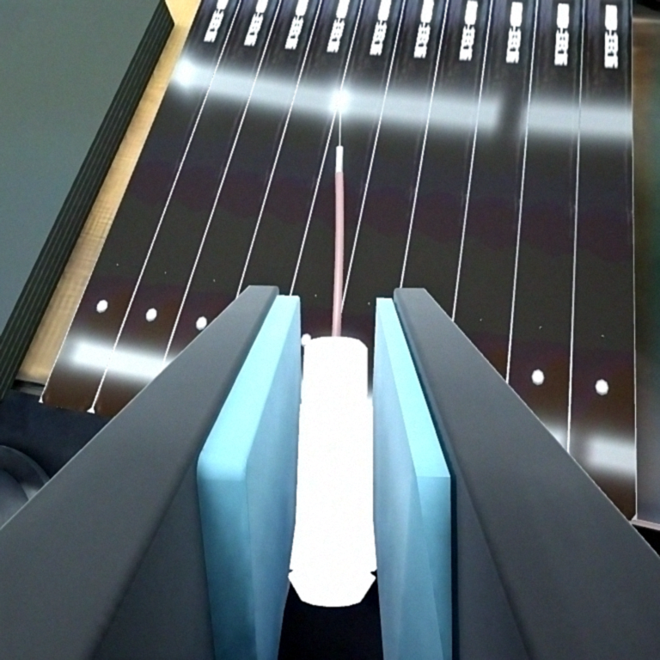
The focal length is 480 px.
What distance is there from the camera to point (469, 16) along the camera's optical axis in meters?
0.146

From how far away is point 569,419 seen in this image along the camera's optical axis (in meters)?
0.103

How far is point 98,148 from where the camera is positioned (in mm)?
135

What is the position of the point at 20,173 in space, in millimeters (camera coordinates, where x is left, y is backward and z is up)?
(84, -130, 43)

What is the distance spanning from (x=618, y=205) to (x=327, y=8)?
0.108 metres

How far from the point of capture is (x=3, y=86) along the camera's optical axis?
14.3 centimetres

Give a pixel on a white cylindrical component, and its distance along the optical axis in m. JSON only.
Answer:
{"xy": [337, 553], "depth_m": 0.061}

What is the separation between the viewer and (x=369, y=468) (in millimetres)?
65

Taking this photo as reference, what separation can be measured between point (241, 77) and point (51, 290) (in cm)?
8.3

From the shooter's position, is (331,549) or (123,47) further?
(123,47)

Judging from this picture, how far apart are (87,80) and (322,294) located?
9.7 cm

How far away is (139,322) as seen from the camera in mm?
120

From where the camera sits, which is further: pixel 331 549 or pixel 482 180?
pixel 482 180

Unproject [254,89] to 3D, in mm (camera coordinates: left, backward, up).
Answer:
(23, -144, 72)

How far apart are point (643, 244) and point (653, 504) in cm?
6.3

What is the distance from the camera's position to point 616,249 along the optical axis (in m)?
0.115

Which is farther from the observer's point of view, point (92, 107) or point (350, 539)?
point (92, 107)

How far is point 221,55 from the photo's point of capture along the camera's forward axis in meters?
0.150
